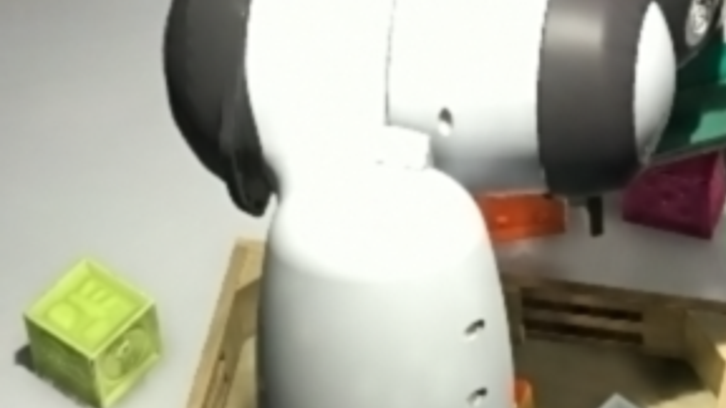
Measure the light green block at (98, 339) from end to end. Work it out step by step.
Physical size ≈ 7.3 cm
Edge pixels: (50, 288), (136, 380)
Size in the image = √((136 − 50)² + (380 − 288)²) = 126 px
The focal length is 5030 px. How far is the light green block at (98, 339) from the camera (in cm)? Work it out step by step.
Distance = focal length × physical size ÷ size in the image = 5030 × 7.3 ÷ 126 = 291.4 cm
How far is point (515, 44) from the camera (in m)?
2.09
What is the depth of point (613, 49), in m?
2.09
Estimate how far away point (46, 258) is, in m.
2.93
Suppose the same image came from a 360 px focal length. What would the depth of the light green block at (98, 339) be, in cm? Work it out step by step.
Distance = focal length × physical size ÷ size in the image = 360 × 7.3 ÷ 126 = 20.9 cm
